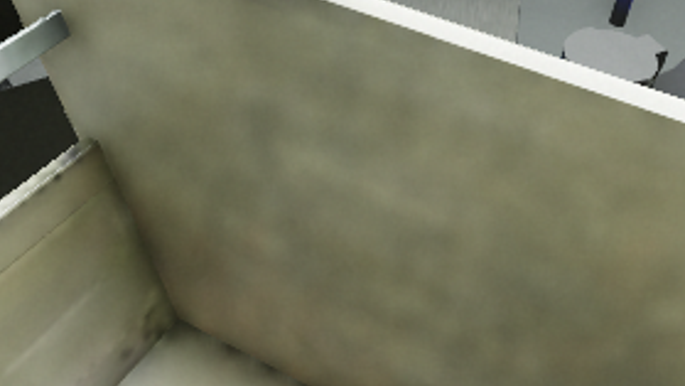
The camera is separated from the spot at (249, 279) by 36.3 cm.
The range from the camera to the spot at (72, 296) is 37.1 cm.
Checking the spot at (290, 340) against the spot at (205, 3), the farther from the camera turns out to be the spot at (290, 340).
